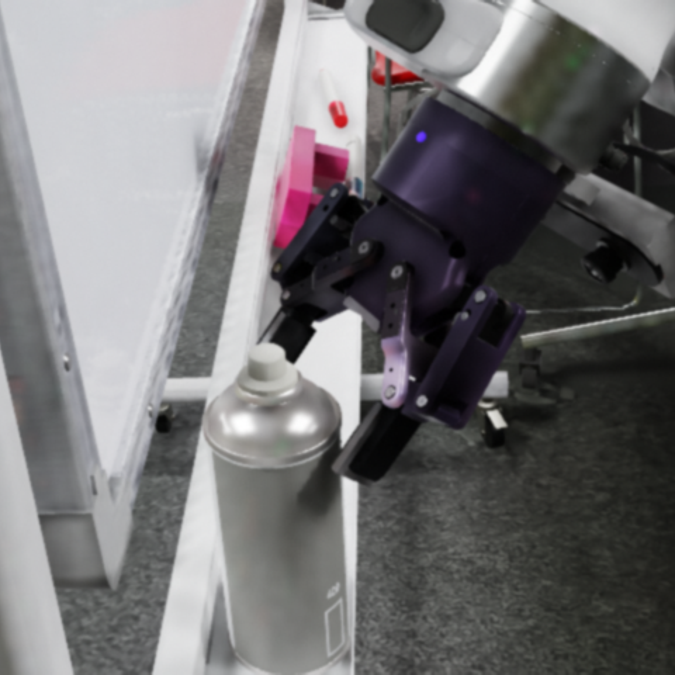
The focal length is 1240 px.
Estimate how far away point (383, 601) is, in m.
1.580
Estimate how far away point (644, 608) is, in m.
1.519
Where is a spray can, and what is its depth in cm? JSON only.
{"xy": [304, 618], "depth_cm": 60.6}
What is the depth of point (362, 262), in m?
0.577
